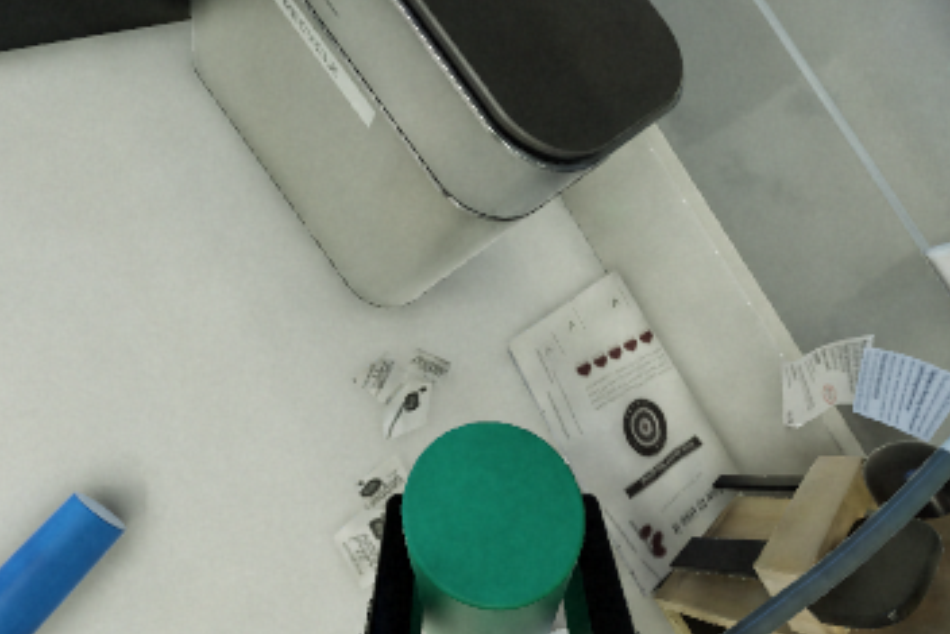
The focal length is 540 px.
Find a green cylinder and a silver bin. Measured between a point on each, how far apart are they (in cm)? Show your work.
Green cylinder: at (476, 530), depth ≈ 8.7 cm
Silver bin: at (433, 125), depth ≈ 20.9 cm
Difference across the image ≈ 9.3 cm
Depth difference = 20.9 - 8.7 = 12.2 cm
Distance = sqrt(difference across the image^2 + depth difference^2) = sqrt(9.3^2 + 12.2^2) = 15.3 cm
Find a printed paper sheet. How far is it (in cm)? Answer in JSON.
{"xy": [659, 427], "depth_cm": 42.8}
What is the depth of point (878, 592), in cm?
25.3
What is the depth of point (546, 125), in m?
0.192
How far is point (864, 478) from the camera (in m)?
0.316
